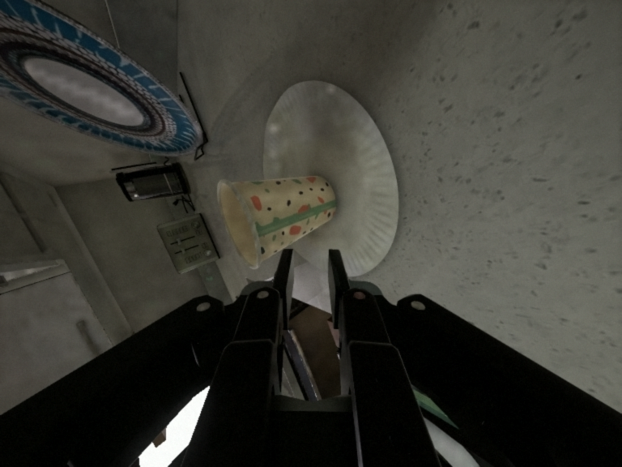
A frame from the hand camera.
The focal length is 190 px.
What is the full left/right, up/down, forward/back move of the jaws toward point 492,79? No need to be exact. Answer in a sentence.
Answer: To touch point 492,79, the robot must shift its gripper 10 centimetres right, 10 centimetres up and 3 centimetres forward.
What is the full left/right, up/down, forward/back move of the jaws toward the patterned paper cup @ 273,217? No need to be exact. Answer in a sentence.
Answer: To touch the patterned paper cup @ 273,217, the robot must shift its gripper 3 centimetres left, 1 centimetre up and 7 centimetres forward.
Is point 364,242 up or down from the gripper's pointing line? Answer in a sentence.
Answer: In the tool frame, the vertical direction toward point 364,242 is down.
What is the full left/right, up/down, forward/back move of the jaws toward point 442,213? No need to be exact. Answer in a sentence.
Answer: To touch point 442,213, the robot must shift its gripper 10 centimetres right, 2 centimetres up and 5 centimetres forward.
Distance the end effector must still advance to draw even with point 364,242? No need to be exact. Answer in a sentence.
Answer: Along the gripper's pointing direction, point 364,242 lies ahead of the fingertips by 9 centimetres.
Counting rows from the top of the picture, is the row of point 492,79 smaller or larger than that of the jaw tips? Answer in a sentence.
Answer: The row number is smaller for point 492,79.
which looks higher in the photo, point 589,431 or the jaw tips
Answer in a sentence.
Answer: In the photo, the jaw tips appear higher than point 589,431.
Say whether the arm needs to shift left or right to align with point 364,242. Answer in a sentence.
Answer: Relative to the gripper, point 364,242 is on the right.
